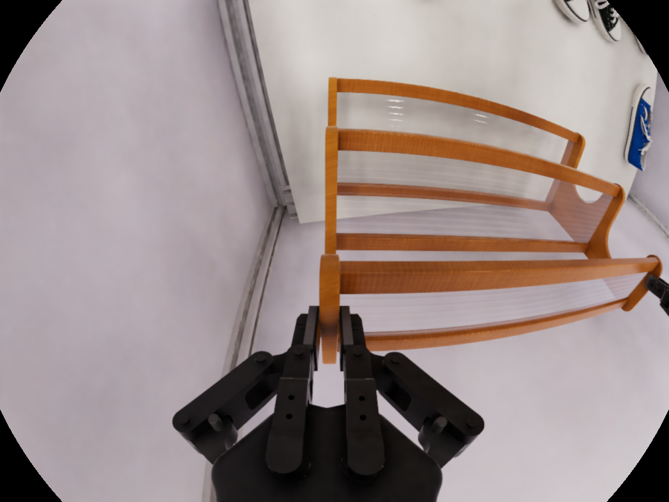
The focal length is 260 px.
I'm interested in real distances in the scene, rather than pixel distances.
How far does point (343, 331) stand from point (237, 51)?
48.9 centimetres

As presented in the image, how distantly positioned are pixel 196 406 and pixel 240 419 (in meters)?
0.024

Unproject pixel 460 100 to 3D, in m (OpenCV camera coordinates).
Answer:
(0.184, -0.220, 0.295)

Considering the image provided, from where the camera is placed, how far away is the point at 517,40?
0.262 metres

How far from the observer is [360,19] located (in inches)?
11.08

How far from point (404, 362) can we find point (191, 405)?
0.099 m

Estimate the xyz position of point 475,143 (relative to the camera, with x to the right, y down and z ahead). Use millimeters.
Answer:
(145, -110, 218)

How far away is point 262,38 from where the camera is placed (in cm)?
29.8

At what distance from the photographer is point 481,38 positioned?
0.913 ft

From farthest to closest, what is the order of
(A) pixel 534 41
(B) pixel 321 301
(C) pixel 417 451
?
1. (A) pixel 534 41
2. (B) pixel 321 301
3. (C) pixel 417 451

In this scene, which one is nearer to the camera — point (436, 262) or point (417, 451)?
point (417, 451)

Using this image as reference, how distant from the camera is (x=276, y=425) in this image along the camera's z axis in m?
0.076

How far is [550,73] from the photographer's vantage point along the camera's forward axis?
0.944ft

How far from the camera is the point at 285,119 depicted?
40.0cm

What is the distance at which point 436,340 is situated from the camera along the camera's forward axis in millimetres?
203

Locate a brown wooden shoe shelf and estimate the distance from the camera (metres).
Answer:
[475,179], 0.246 metres

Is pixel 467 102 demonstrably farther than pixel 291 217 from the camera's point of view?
No

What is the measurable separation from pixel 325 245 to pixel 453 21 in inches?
16.71
